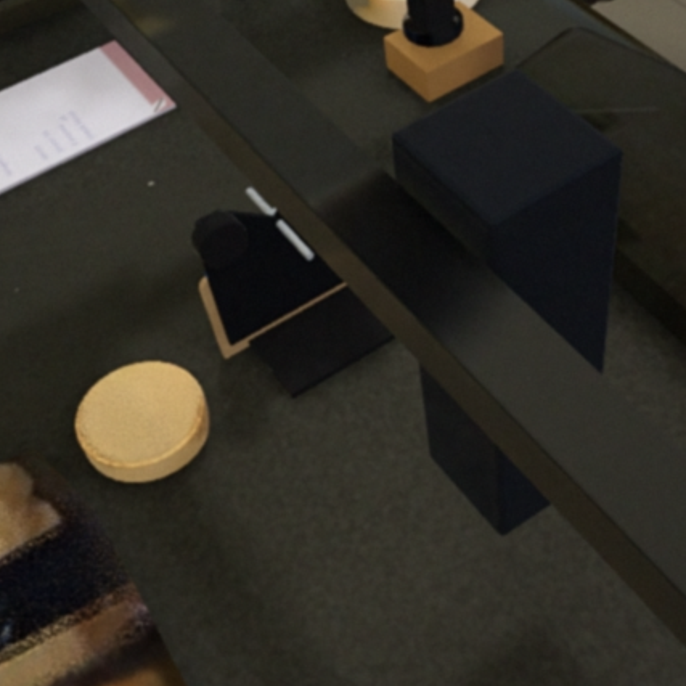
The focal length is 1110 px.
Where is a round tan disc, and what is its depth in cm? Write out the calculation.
Position in the image: (155, 404)
Edge pixels: (85, 451), (202, 392)
Size in the image = sqrt((202 - 85)^2 + (451 - 392)^2) = 131 px
True size ≈ 6.1 cm
Distance from the camera = focal length * true size / size in the image = 1110 * 6.1 / 131 = 51.7 cm
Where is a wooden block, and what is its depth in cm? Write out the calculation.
Position in the image: (402, 55)
Edge pixels: (397, 74), (493, 26)
Size in the image = sqrt((493 - 397)^2 + (74 - 26)^2) = 107 px
True size ≈ 6.5 cm
Distance from the camera = focal length * true size / size in the image = 1110 * 6.5 / 107 = 67.4 cm
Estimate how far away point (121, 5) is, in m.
0.36
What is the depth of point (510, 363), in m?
0.26
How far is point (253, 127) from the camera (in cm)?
31.7
